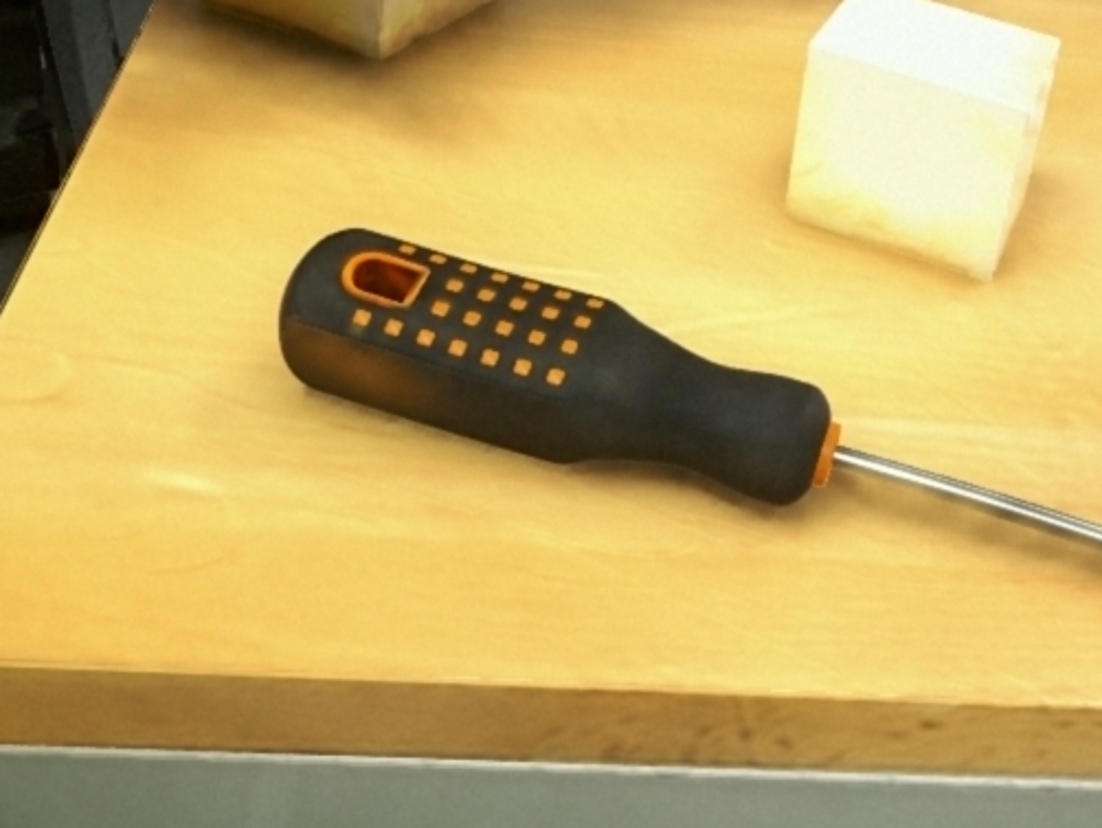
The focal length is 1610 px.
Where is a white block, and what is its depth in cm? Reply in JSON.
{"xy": [916, 165], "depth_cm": 36.7}
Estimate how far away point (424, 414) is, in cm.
29.8
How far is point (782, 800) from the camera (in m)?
0.28
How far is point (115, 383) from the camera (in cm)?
30.2
